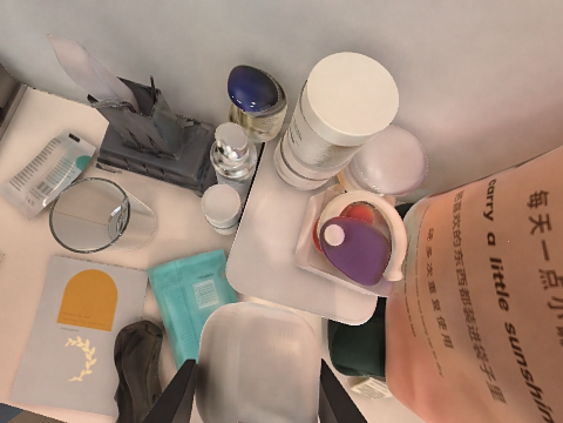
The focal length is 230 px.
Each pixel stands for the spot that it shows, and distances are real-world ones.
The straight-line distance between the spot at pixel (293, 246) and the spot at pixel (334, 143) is 4.4 inches.
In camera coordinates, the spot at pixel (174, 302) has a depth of 10.9 inches.
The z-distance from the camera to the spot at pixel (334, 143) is 6.2 inches.
